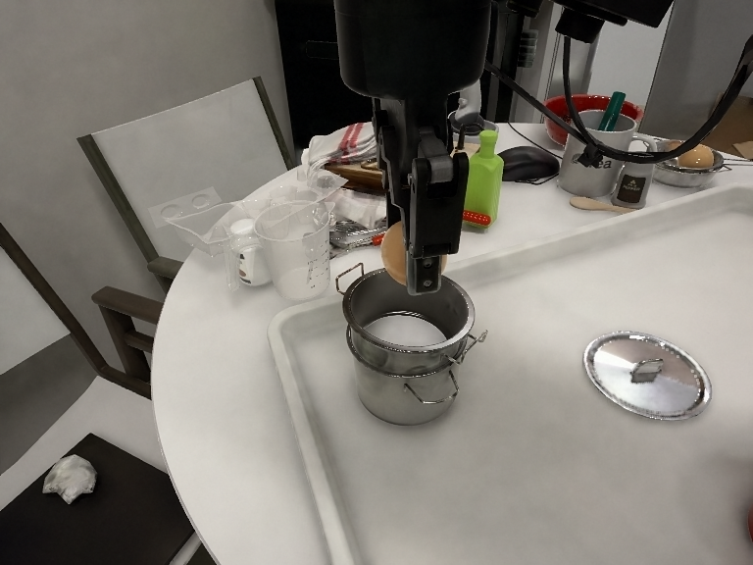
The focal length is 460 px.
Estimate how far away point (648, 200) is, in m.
0.649
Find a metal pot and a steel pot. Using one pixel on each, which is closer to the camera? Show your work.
Metal pot: pixel (430, 319), depth ≈ 40.4 cm
Steel pot: pixel (404, 399), depth ≈ 35.2 cm
Compare the depths: 35.2 < 40.4
Closer to the camera: steel pot
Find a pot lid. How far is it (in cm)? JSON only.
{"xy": [639, 372], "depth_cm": 40.4}
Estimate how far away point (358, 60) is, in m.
0.216
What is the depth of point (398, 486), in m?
0.338
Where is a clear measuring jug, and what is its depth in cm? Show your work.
Pixel: (285, 254)
Edge pixels: (222, 245), (329, 252)
Size in pixels = √((329 − 222)² + (252 − 245)²) = 107 px
Physical size ≈ 10.9 cm
Distance = focal length × physical size ÷ size in pixels = 460 × 10.9 ÷ 107 = 46.9 cm
